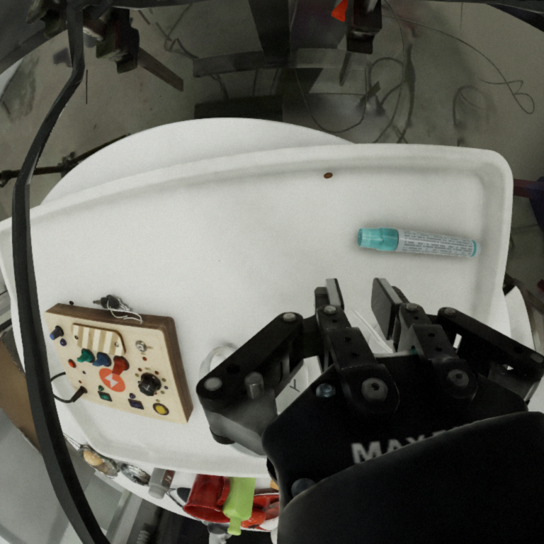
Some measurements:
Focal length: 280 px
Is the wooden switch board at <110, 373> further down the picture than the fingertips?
Yes.
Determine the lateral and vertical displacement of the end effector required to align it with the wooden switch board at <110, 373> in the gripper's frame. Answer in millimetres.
Shift 273 millimetres left and 149 millimetres down.
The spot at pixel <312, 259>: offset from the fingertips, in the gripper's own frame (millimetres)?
The gripper should go 22 millimetres left, 12 millimetres down and 99 millimetres forward.
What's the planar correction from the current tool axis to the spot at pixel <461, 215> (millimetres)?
The sideways and vertical offset from the gripper's axis to the spot at pixel <461, 215> is 133 millimetres right and 37 millimetres up.
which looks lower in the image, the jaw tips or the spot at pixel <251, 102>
In the image, the jaw tips appear lower than the spot at pixel <251, 102>.
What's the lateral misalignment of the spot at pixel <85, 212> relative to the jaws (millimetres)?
Close to 273 millimetres left.
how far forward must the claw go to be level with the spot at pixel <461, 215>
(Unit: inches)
About 4 inches, forward only.
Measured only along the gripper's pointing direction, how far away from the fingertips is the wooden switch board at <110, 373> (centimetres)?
6 centimetres along the approach axis.
